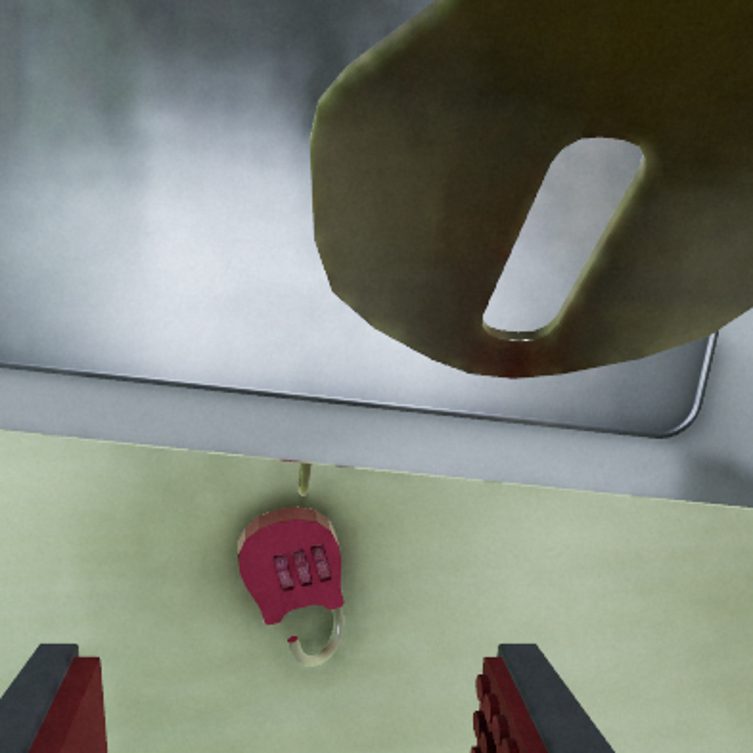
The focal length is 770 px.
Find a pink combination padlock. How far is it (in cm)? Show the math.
Position in the image: (276, 547)
Edge pixels: (251, 595), (340, 580)
Size in pixels = √((340 - 251)² + (595 - 580)²) = 90 px
Physical size ≈ 2.7 cm
Depth = focal length × physical size / size in pixels = 770 × 2.7 / 90 = 23.1 cm
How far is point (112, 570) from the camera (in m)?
0.241
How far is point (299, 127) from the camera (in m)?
0.212
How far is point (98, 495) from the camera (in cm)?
23.6
